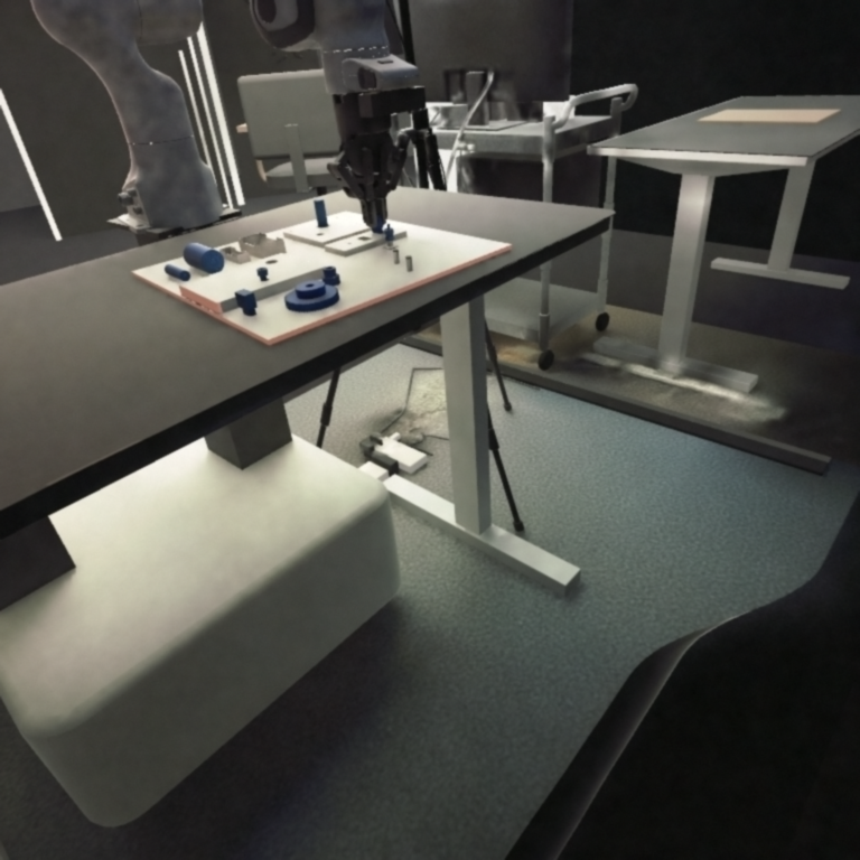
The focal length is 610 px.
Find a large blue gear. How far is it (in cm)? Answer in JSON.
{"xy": [317, 293], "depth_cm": 68.4}
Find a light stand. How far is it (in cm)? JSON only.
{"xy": [428, 151], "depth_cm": 130.3}
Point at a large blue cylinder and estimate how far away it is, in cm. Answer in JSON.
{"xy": [204, 258], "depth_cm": 80.7}
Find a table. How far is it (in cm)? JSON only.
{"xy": [775, 151], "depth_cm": 167.6}
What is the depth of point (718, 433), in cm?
185.3
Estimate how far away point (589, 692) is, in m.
1.185
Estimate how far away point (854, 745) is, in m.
0.631
